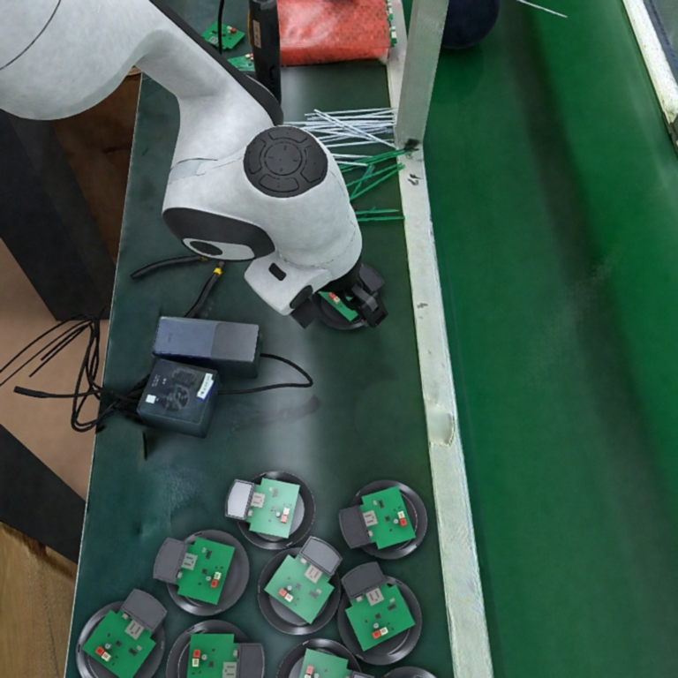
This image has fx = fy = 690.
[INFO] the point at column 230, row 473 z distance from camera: 800 mm
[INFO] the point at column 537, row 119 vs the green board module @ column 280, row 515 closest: The green board module @ column 280, row 515
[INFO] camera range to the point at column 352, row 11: 1126 mm
